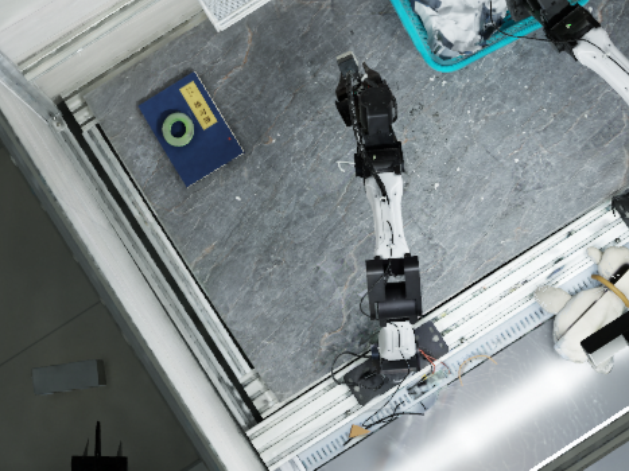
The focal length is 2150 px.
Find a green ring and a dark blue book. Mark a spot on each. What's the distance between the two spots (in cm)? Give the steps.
Green ring: at (190, 125), depth ≈ 412.8 cm
Dark blue book: at (216, 135), depth ≈ 413.6 cm
Offset in the image plane ≈ 5.2 cm
Depth offset = 413.6 - 412.8 = 0.8 cm
Total distance = √(offset in the image plane² + depth offset²) = √(5.2² + 0.8²) = 5.3 cm
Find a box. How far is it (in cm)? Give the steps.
Pixel: (53, 380)
Edges: (32, 382), (104, 371)
Size in the image = √((104 - 32)² + (382 - 371)²) = 73 px
Physical size ≈ 14.4 cm
Depth = focal length · physical size / size in the image = 2150 · 14.4 / 73 = 424.1 cm
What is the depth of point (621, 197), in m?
4.073
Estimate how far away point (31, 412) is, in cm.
410.8
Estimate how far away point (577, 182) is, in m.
4.116
